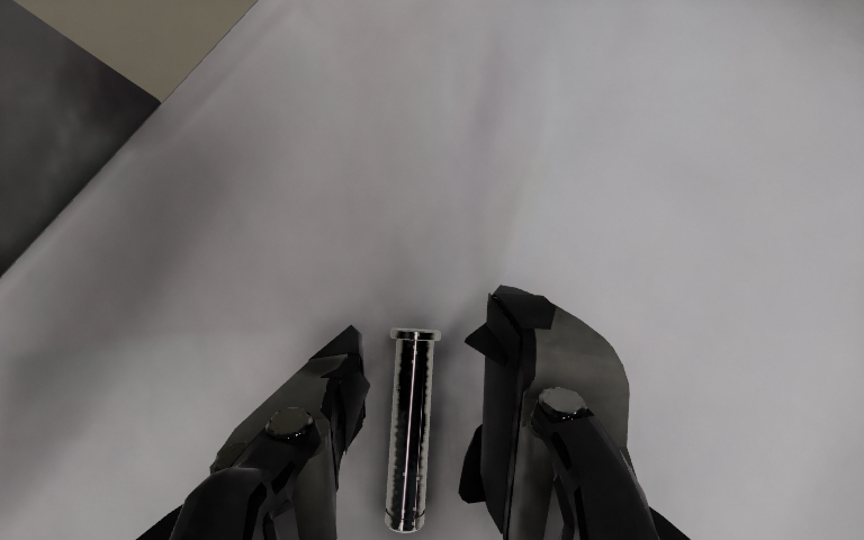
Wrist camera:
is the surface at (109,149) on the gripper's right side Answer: No
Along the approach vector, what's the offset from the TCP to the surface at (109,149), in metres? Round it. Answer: 0.04 metres
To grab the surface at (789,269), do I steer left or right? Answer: Right
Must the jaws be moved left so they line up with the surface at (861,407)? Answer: No
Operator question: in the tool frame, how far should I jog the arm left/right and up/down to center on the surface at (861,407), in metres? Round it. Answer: 0.16 metres to the right, 0.03 metres down
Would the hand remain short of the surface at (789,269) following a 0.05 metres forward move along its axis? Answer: No
